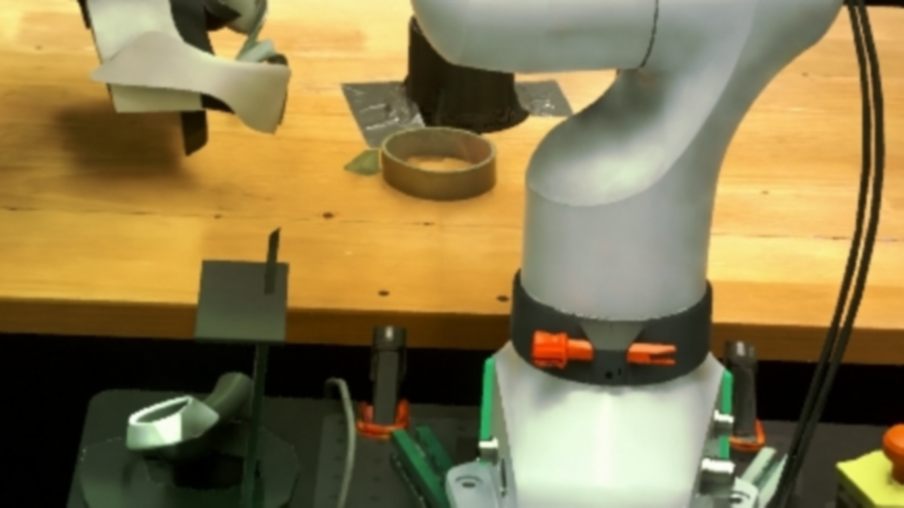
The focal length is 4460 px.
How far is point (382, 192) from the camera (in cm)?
318.5
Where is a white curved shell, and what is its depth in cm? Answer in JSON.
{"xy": [159, 51], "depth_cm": 312.9}
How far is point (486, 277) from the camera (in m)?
3.056
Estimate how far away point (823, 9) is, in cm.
255.4
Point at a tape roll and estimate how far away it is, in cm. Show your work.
Location: (442, 188)
Opposite edges: (348, 164), (497, 164)
Span in the image = 497 − 348 = 149 px
Actual span ≈ 10.9 cm
Depth = focal length × actual span ÷ span in the image = 4460 × 10.9 ÷ 149 = 326.3 cm
